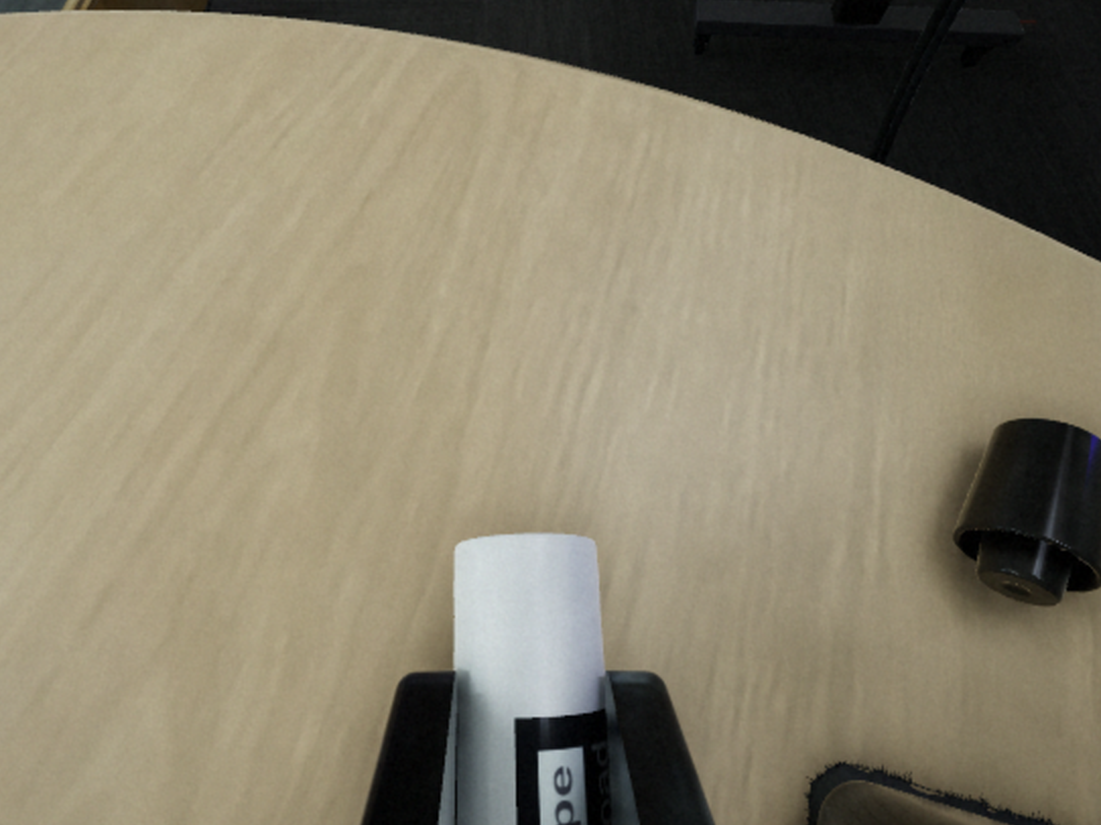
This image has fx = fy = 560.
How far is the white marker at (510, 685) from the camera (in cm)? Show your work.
Real span ≈ 1.6 cm
Opposite edges: (457, 686), (605, 684)
Apparent span = √((605 − 457)² + (686 − 684)²) = 148 px
Distance from the camera = focal length × real span ÷ apparent span = 560 × 1.6 ÷ 148 = 6.1 cm
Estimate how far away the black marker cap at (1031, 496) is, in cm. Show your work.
Real span ≈ 3.0 cm
Opposite edges: (1029, 603), (1034, 418)
Apparent span = √((1034 − 1029)² + (603 − 418)²) = 185 px
Distance from the camera = focal length × real span ÷ apparent span = 560 × 3.0 ÷ 185 = 9.1 cm
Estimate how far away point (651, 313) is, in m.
0.120
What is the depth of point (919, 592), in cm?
9.5
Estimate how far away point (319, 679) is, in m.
0.091
